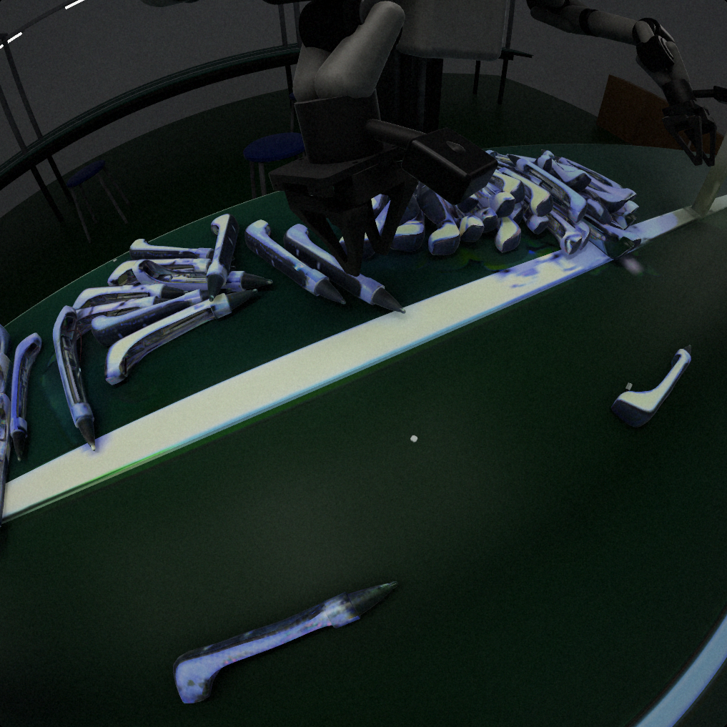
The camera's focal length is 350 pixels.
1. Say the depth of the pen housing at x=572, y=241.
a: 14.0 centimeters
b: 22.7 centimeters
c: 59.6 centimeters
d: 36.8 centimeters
d
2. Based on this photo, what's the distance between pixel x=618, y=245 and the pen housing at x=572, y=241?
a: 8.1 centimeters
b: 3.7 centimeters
a
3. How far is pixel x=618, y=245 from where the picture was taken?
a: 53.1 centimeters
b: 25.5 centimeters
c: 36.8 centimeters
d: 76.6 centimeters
c
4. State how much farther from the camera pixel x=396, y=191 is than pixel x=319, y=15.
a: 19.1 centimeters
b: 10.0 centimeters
b
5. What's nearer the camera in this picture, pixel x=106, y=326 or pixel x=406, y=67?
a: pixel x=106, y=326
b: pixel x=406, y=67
a
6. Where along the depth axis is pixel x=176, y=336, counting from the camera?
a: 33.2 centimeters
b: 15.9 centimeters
a
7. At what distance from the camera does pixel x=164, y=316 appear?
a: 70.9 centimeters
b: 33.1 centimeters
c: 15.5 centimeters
b
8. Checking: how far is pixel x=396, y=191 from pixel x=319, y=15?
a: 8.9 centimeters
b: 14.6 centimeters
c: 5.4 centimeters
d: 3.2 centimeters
b
